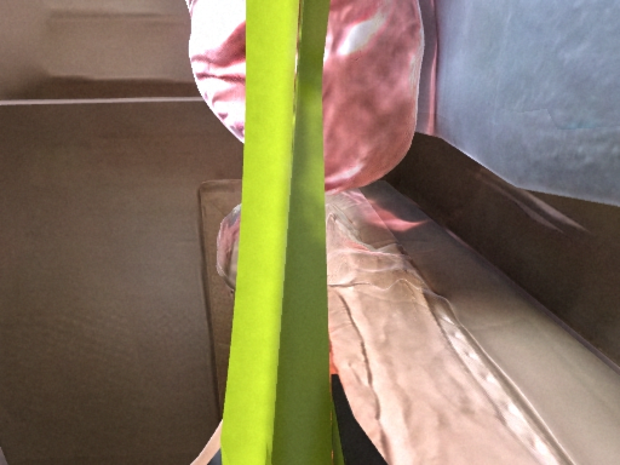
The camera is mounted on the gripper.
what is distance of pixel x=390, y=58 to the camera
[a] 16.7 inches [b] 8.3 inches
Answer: a
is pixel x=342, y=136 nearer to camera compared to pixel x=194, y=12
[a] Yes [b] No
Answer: a
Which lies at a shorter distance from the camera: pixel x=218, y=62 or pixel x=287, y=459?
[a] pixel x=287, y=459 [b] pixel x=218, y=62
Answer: a
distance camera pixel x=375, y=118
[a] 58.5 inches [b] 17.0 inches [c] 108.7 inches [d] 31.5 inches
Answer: b
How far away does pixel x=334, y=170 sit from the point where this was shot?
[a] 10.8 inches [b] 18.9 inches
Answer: b
